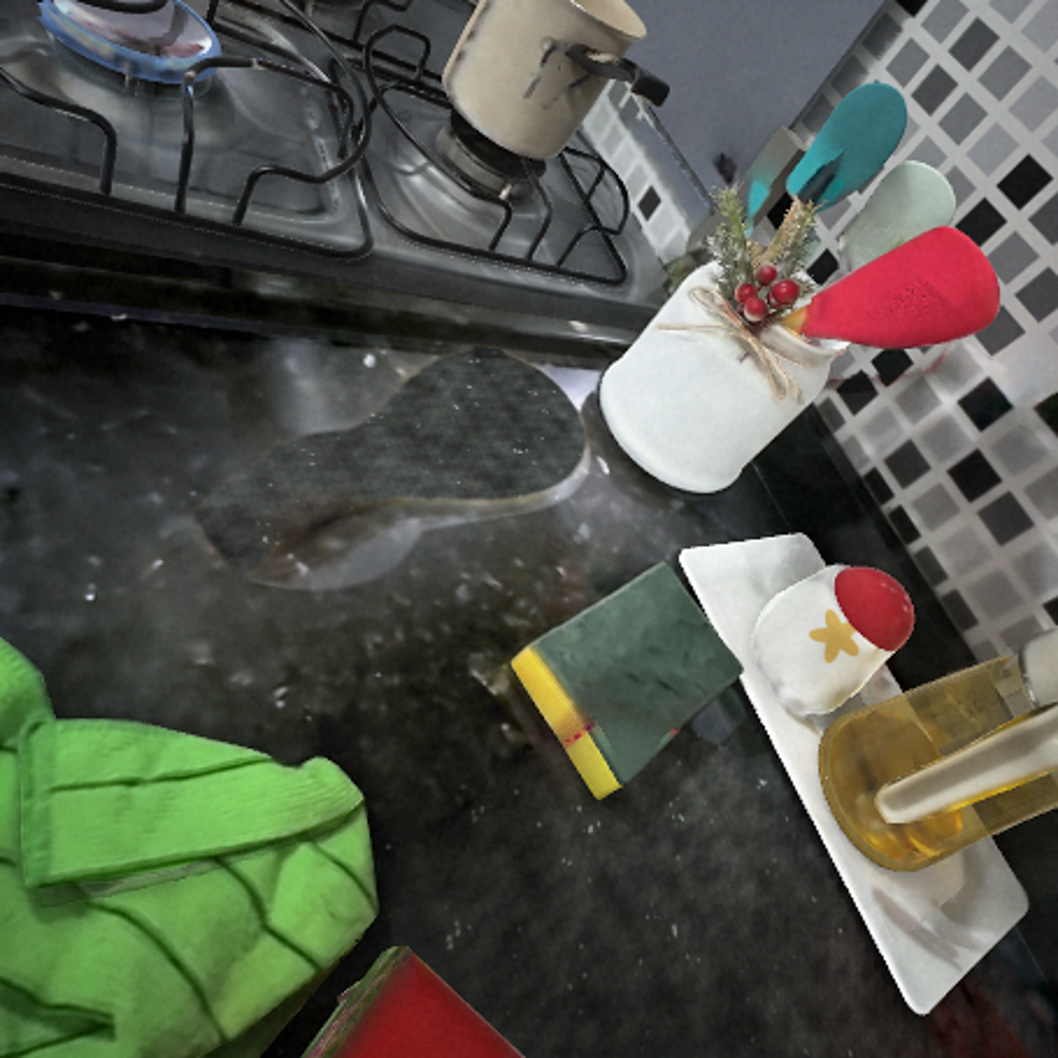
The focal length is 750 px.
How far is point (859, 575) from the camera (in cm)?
42.3
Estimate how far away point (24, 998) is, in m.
0.200
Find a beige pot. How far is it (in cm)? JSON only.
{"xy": [512, 54], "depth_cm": 51.0}
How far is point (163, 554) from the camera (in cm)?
31.0
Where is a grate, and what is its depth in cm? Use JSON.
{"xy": [368, 231], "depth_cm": 47.1}
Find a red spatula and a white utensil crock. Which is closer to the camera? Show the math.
Red spatula: pixel (945, 298), depth ≈ 39.3 cm
White utensil crock: pixel (703, 389), depth ≈ 45.5 cm
Comparison: 39.3 < 45.5
Answer: red spatula
